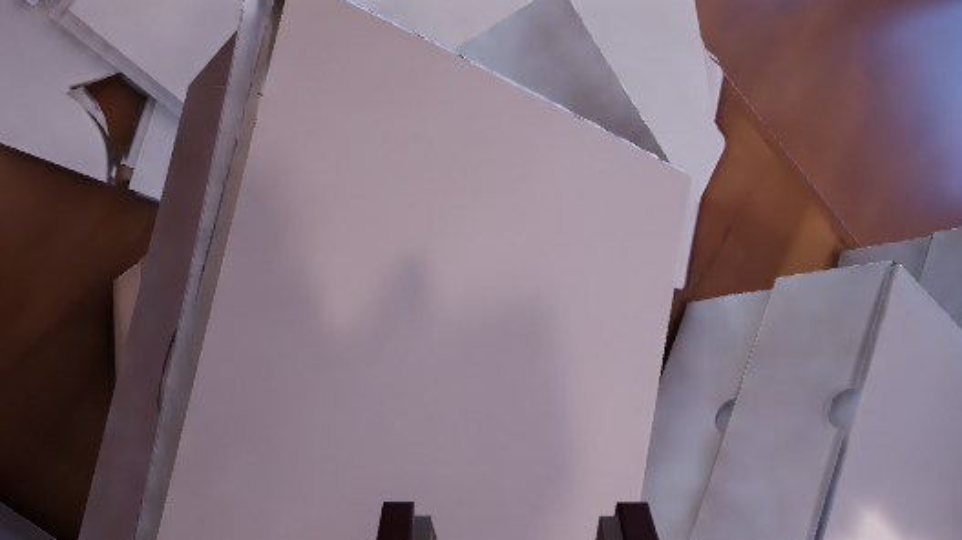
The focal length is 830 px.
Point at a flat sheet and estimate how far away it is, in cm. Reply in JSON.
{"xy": [15, 81], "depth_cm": 32.6}
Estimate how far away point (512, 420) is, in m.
0.191
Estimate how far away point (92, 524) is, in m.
0.191
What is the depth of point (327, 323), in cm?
16.7
